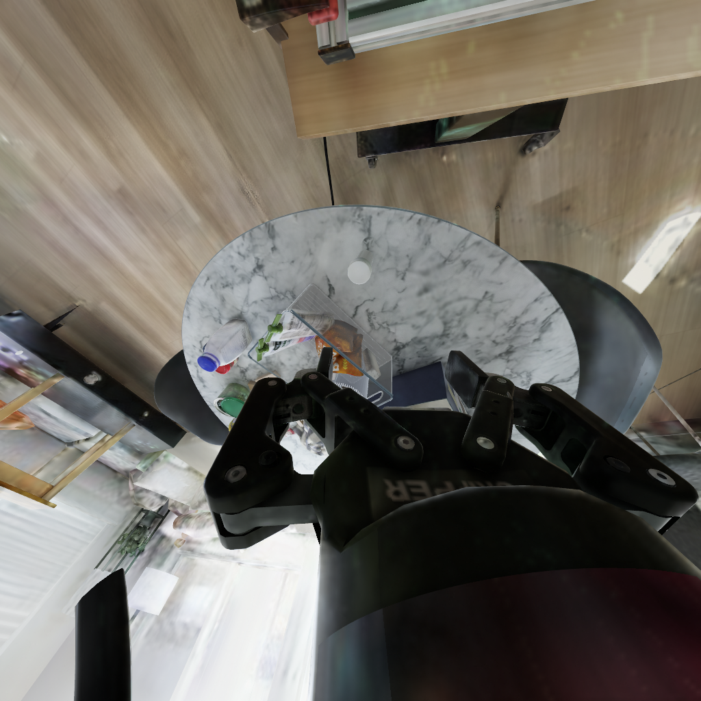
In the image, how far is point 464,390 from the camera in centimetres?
13.9

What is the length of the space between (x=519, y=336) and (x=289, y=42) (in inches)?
22.64

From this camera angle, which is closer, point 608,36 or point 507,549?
point 507,549

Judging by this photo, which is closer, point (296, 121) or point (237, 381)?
point (296, 121)

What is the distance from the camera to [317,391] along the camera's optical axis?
10.2 centimetres

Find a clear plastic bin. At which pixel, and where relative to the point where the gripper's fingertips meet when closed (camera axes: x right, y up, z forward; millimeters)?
(354, 352), offset (-20, -1, 256)

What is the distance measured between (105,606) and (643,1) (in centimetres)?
56.8

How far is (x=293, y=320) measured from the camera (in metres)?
0.392

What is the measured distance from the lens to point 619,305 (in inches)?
15.26

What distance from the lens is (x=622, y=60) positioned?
26.4 centimetres

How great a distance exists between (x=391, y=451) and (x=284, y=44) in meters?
0.497

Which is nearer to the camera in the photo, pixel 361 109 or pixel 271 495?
pixel 271 495

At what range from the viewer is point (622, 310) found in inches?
15.16

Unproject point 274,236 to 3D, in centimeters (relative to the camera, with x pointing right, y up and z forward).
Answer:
(-14.0, 20.9, 42.2)

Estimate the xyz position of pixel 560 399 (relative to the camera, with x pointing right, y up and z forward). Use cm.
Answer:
(9.4, -2.2, 10.3)

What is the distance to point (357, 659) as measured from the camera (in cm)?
3.0

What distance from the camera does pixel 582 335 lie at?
0.494m

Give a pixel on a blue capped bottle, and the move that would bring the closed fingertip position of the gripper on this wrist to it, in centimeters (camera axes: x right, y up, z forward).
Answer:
(225, 336), offset (-29.0, 3.2, 31.5)

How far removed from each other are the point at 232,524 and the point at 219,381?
2.444ft
